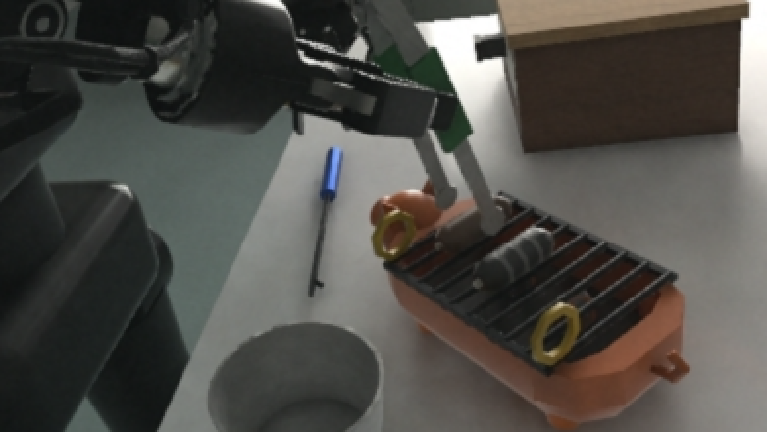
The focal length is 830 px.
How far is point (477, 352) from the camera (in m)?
0.537
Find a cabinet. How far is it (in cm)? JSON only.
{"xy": [563, 61], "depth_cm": 75.9}
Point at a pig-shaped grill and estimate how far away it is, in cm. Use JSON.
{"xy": [410, 224], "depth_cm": 59.8}
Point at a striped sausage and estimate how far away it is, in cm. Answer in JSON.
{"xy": [501, 260], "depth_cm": 54.3}
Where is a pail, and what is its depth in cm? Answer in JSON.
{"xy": [312, 423], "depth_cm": 56.0}
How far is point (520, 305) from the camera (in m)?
0.531
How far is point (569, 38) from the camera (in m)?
0.744
